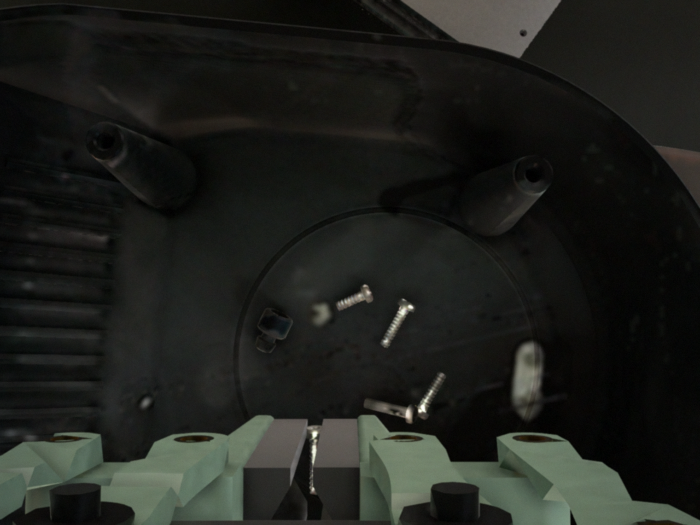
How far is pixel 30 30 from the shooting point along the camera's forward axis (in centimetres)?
17.0

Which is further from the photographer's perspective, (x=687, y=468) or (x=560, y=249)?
(x=560, y=249)

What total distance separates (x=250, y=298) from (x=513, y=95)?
94mm

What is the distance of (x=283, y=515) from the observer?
14.1cm

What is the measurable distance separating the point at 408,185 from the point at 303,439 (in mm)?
93

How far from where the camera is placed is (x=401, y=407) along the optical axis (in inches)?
8.37

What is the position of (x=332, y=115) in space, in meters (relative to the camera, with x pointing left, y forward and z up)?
(0.005, 0.213, 0.041)

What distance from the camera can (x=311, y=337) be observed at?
220 mm

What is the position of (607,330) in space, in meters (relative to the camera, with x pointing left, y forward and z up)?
(-0.074, 0.219, -0.020)

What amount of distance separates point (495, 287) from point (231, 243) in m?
0.08

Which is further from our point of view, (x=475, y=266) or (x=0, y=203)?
(x=475, y=266)

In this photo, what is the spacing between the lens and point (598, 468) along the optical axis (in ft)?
0.31

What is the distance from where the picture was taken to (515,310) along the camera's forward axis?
0.722 feet

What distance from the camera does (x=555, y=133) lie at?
7.30 inches

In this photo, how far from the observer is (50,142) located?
19.7cm

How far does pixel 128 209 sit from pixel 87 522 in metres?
0.15

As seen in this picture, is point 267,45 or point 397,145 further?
point 397,145
